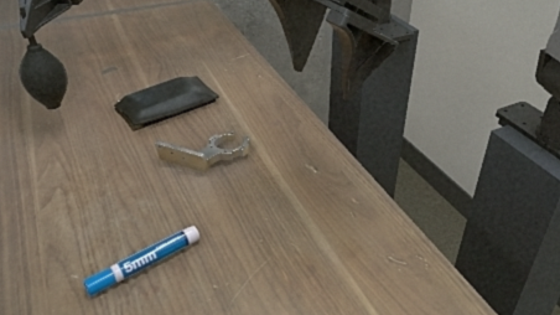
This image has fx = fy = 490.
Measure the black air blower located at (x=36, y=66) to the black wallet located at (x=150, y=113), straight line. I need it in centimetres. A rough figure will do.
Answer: Just about 16cm.
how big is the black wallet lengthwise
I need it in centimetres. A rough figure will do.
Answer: Looks like 14cm.
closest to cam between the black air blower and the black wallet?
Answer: The closer one is the black air blower.
